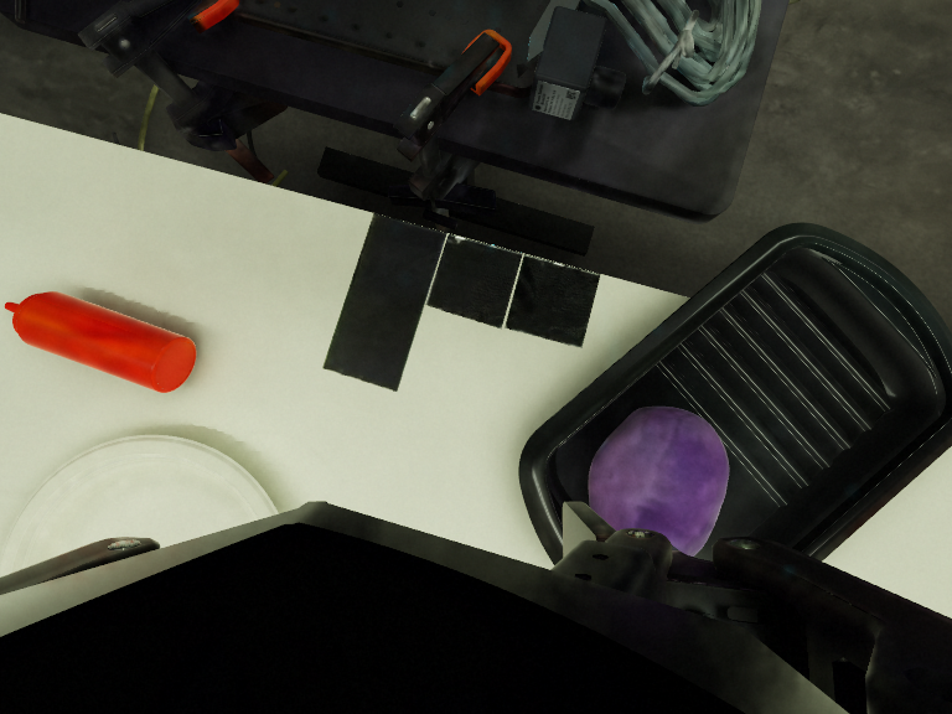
Operator: How far should you strafe to line up with the red bottle seen at (x=78, y=335) (cm)? Leave out the unit. Use signs: + is right.
Robot: -21.3
Operator: what's the in-plane offset to the surface at (x=619, y=114) from the tool tip's line
In cm, please. Leave out the unit. Positive means right and down.
Robot: (12.2, -25.3)
Operator: Which way is the surface at (x=352, y=41) from the fingertips, left or right, and how far (cm)? Leave out the unit. Positive means right.
Robot: -7.8
Operator: Find the depth of the surface at (x=352, y=41). In cm, please. Leave out the unit.
Robot: 33.6
Operator: if the hand moves 20 cm straight ahead, does it still fall short of the red bottle seen at (x=78, y=335)
Robot: no
